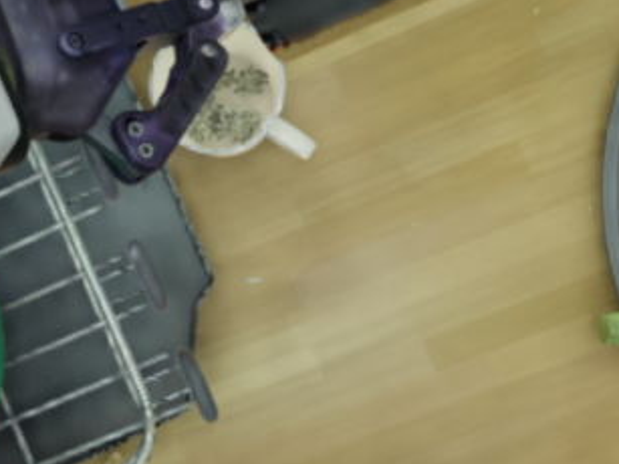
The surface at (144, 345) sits 59.5 cm from the camera.
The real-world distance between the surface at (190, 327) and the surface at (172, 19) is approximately 25.9 cm.
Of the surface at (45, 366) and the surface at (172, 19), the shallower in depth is the surface at (172, 19).
